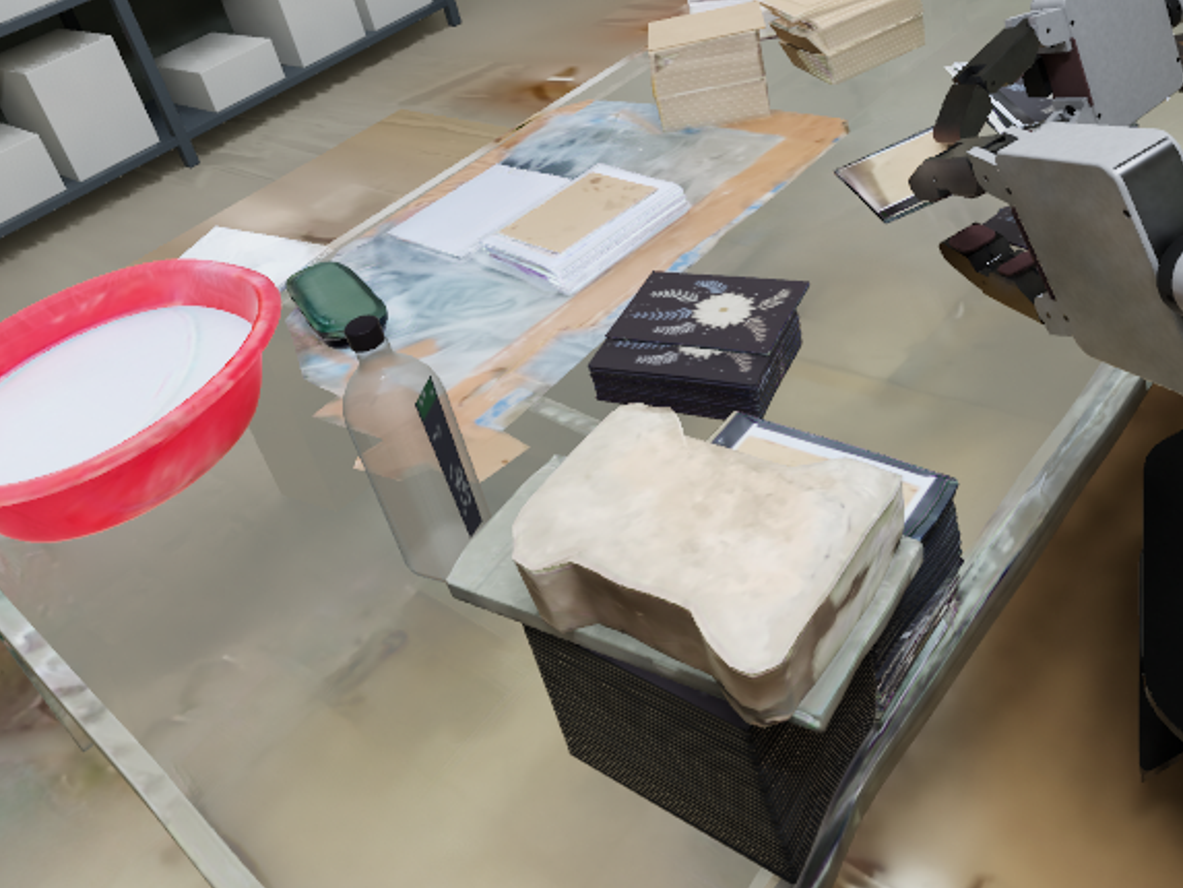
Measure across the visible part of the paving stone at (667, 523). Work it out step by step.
Physical size ≈ 19.7 cm
Edges: (555, 469), (860, 616)
Size in pixels = √((860 - 555)² + (616 - 469)²) = 339 px
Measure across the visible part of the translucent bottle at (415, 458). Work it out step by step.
Physical size ≈ 8.2 cm
Edges: (369, 479), (464, 438)
Size in pixels = √((464 - 369)² + (479 - 438)²) = 103 px
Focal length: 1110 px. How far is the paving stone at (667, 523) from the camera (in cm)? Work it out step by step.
Depth = focal length · physical size / size in pixels = 1110 · 19.7 / 339 = 64.5 cm
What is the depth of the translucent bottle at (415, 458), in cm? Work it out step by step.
Depth = focal length · physical size / size in pixels = 1110 · 8.2 / 103 = 88.4 cm
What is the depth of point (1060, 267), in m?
0.694
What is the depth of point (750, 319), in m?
1.066
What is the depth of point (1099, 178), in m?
0.595
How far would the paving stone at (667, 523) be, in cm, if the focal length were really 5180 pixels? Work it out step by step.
Depth = focal length · physical size / size in pixels = 5180 · 19.7 / 339 = 301.0 cm
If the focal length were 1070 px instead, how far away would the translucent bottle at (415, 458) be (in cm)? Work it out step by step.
Depth = focal length · physical size / size in pixels = 1070 · 8.2 / 103 = 85.2 cm
